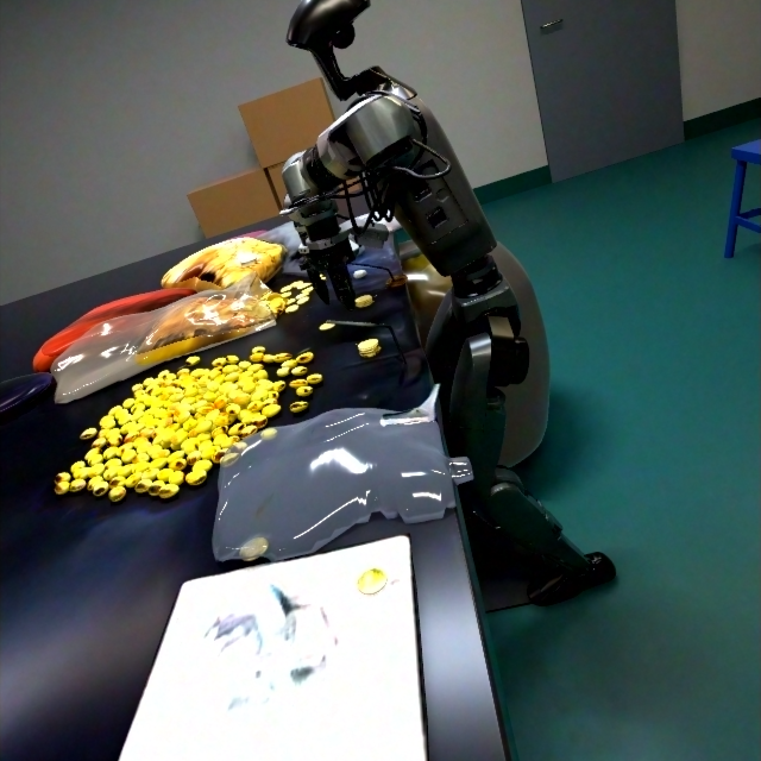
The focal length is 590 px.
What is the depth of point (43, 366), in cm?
141.4
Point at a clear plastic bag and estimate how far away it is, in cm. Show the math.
Position in the image: (322, 460)
Opposite edges: (216, 509), (443, 448)
Size in pixels = √((443 − 216)² + (509 − 448)²) = 235 px
Physical size ≈ 25.7 cm
Depth = focal length × physical size / size in pixels = 590 × 25.7 / 235 = 64.5 cm
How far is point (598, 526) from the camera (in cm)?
149.6
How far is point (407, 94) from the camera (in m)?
0.915
